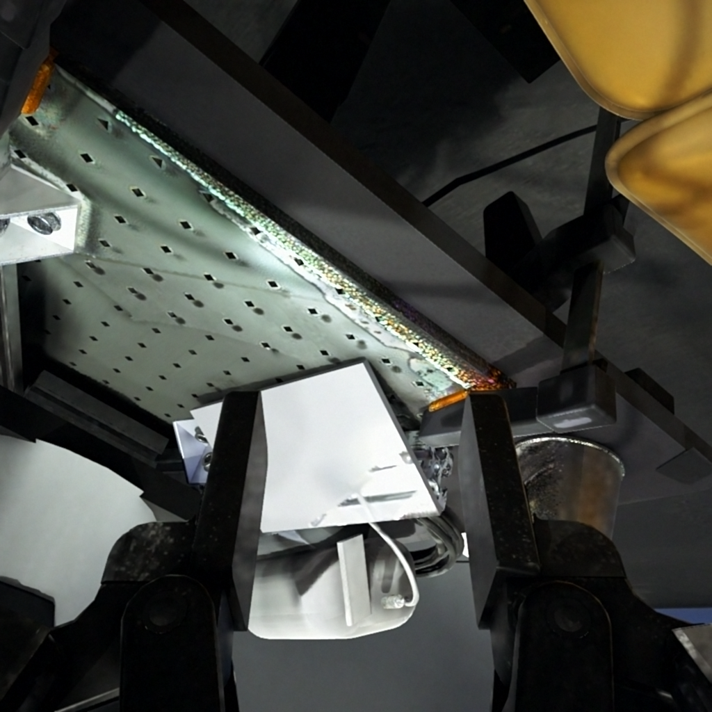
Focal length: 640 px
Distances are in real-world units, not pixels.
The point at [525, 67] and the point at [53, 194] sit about 78.2 centimetres from each other.
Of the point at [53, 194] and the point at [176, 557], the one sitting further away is the point at [53, 194].
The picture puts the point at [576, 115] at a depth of 104.1 centimetres.
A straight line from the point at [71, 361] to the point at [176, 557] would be 40.0 centimetres long.
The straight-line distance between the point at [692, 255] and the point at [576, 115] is 37.4 centimetres.
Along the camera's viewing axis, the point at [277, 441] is 41.6 centimetres out.
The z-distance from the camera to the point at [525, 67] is 90.6 centimetres.
